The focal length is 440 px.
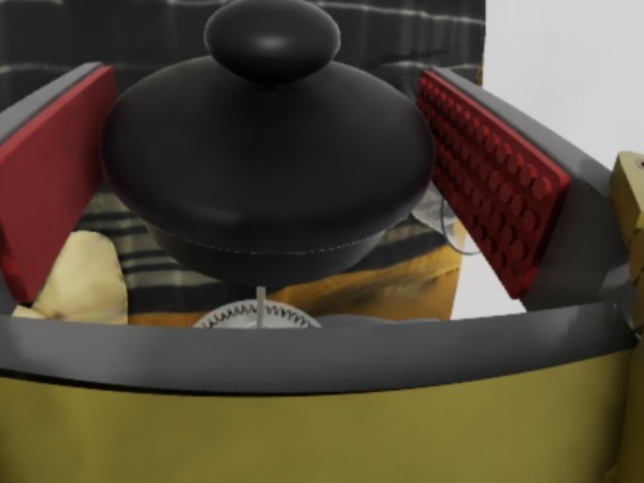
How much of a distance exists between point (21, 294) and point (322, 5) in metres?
0.29

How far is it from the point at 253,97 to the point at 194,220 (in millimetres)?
31

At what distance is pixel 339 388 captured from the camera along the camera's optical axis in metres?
0.02

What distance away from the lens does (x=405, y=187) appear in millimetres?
74

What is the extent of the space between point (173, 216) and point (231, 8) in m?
0.04

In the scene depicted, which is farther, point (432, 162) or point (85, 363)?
point (432, 162)

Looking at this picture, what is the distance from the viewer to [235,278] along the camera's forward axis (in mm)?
81

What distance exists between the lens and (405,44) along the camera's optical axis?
12.72 inches

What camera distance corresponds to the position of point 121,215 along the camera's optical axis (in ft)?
0.89

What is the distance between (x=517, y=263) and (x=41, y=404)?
63 millimetres

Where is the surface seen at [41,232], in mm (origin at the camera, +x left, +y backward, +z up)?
(42, -56, 1)

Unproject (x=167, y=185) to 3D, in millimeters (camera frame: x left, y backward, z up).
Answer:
(24, -65, 9)

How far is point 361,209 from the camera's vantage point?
0.224ft

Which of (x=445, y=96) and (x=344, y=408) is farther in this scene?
(x=445, y=96)

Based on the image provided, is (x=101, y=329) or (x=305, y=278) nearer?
(x=101, y=329)

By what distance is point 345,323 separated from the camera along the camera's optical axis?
1.145 ft

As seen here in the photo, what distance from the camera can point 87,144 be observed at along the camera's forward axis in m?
0.07
